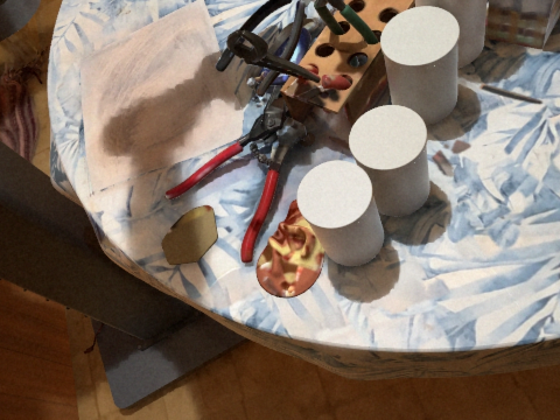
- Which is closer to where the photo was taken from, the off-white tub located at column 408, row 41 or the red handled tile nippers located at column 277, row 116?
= off-white tub
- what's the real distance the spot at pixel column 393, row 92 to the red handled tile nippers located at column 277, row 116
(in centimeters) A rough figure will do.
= 14
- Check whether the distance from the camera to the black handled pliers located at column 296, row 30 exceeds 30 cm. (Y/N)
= Y
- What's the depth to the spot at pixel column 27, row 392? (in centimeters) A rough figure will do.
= 128
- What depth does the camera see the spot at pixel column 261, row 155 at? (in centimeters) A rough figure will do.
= 65
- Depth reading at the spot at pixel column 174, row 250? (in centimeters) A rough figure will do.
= 66
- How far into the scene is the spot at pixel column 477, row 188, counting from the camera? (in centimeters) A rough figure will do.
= 59
